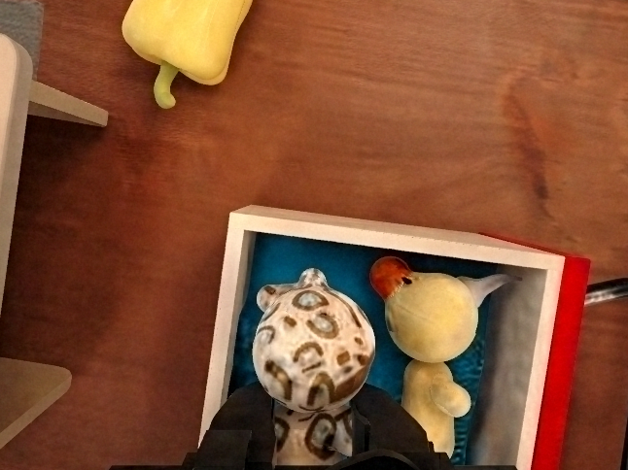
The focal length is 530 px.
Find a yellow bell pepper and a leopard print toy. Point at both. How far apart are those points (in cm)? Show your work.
Yellow bell pepper: at (164, 14), depth ≈ 21.2 cm
Leopard print toy: at (306, 360), depth ≈ 14.0 cm
Gap in the image plane ≈ 13.2 cm
Depth gap = 21.2 - 14.0 = 7.2 cm
Straight-line distance = √(gap in the image plane² + depth gap²) = √(13.2² + 7.2²) = 15.0 cm
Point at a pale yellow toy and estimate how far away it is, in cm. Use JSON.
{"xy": [427, 319], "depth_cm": 17.9}
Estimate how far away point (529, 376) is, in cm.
17.8
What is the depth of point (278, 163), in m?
0.259
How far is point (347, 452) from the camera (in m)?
0.150
